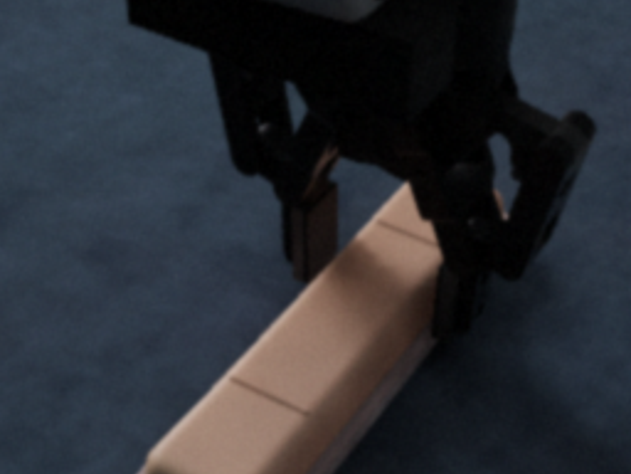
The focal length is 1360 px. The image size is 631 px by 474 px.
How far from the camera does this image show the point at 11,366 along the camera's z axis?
0.498 m

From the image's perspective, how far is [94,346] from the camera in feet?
1.661

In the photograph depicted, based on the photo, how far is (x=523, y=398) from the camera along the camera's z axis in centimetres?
48.7

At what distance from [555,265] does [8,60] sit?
278mm

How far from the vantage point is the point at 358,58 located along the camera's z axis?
1.154ft

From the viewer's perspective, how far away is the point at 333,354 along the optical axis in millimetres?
471

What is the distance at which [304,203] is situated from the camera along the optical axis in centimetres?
50.2

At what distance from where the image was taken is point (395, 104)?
35.4cm

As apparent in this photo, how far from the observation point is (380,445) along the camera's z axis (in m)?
0.470

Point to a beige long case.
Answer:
[272,443]

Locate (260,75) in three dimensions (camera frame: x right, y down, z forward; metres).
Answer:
(-0.019, -0.056, 0.480)

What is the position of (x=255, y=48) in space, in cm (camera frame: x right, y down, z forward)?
(-1.6, -5.0, 37.0)
